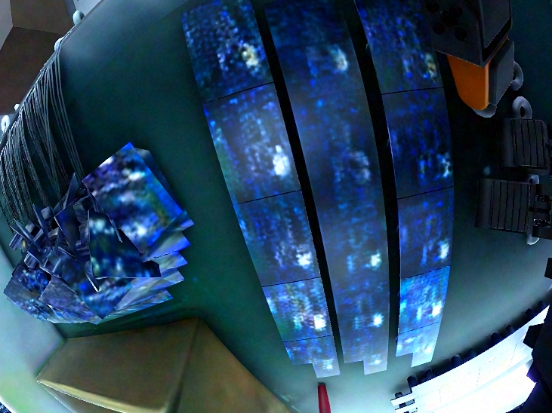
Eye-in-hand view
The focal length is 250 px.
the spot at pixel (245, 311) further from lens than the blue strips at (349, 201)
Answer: Yes.
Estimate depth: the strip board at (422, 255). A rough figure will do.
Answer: Relative to the camera, the strip board at (422, 255) sits at a depth of 0.10 meters.
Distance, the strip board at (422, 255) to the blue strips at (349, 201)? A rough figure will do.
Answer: The real-world distance between the strip board at (422, 255) and the blue strips at (349, 201) is approximately 0.04 meters.
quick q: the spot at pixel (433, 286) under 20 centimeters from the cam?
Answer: Yes.
